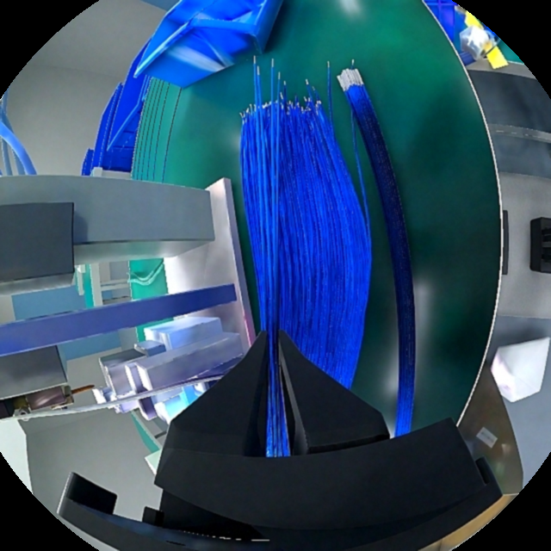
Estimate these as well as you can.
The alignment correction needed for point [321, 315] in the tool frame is twenty-eight millimetres right and five millimetres up.
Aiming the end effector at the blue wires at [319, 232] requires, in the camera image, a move up.
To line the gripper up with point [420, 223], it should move eighty-two millimetres right and sixty-one millimetres up.
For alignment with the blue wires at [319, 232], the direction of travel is right.
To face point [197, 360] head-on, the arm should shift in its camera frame down.
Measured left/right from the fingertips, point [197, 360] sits fifty-two millimetres left.
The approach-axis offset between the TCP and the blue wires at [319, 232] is thirty-two millimetres.
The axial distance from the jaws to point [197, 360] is fifteen millimetres.
